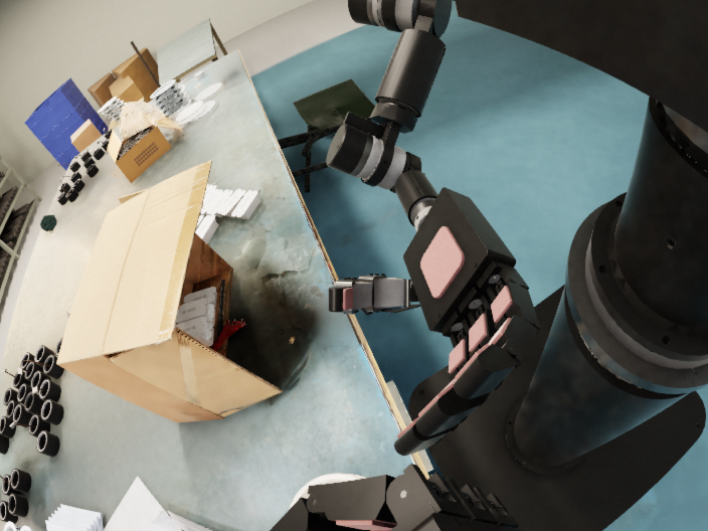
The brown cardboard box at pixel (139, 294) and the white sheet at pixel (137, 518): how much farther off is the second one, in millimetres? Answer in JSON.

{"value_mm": 90}

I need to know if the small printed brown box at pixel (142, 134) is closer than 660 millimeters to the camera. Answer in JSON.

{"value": false}

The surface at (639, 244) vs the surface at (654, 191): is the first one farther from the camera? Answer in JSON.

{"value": true}

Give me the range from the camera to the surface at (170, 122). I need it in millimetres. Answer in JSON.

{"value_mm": 1319}

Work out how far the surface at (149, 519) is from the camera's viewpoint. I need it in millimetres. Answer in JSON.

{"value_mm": 492}

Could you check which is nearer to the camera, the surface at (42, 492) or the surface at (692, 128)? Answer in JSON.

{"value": "surface at (692, 128)"}

